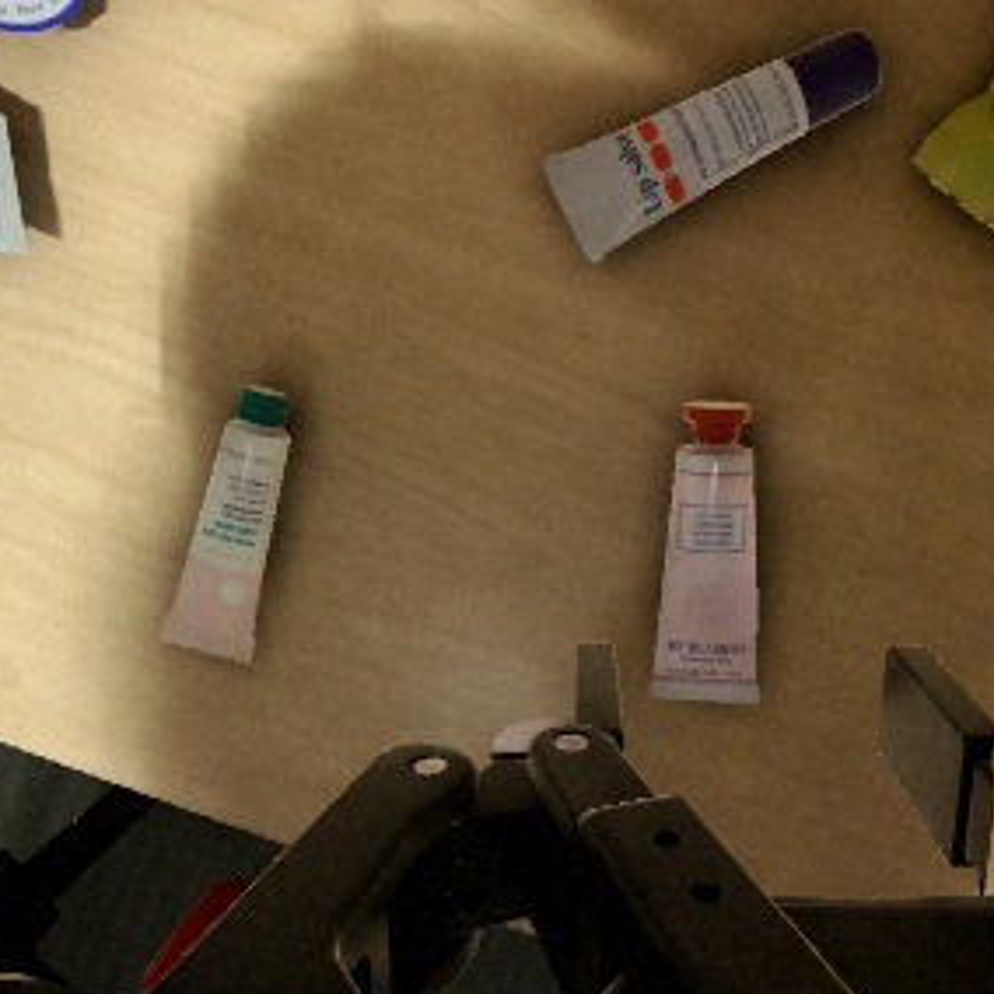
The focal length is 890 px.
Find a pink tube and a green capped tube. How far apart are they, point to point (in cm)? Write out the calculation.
Pink tube: pixel (705, 512), depth ≈ 22.3 cm
Green capped tube: pixel (194, 617), depth ≈ 23.3 cm
Gap across the image ≈ 13.6 cm
Depth gap = 23.3 − 22.3 = 1.0 cm
Straight-line distance = √(gap across the image² + depth gap²) = √(13.6² + 1.0²) = 13.6 cm
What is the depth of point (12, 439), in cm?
23.1
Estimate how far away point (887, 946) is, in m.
0.086
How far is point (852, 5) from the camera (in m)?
0.225
